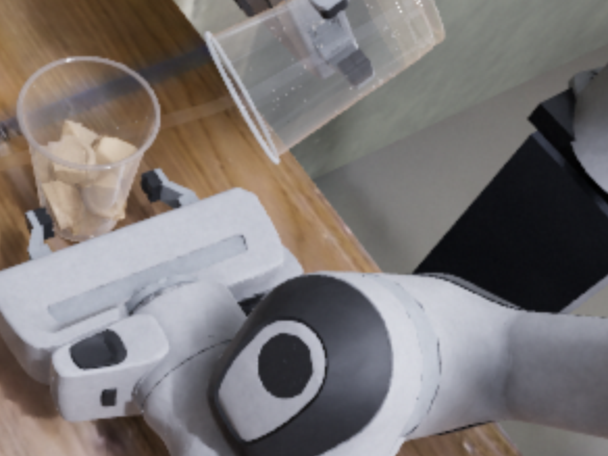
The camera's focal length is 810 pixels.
depth diff pixel (121, 5) - the clear cup seen at (292, 57):
10.6 inches
the clear cup seen at (292, 57) to pixel (411, 73) straight line:
48.2 inches
pixel (273, 302) z-depth:
16.3 inches
spatial distance pixel (267, 411) to pixel (592, 42):
79.9 inches
lens-to-pixel (267, 411) distance:
15.8 inches
farther from camera (pixel (19, 40) vs pixel (411, 73)):
pixel (411, 73)
pixel (496, 142) camera depth:
79.7 inches
distance pixel (273, 302) to pixel (19, 40):
16.4 inches
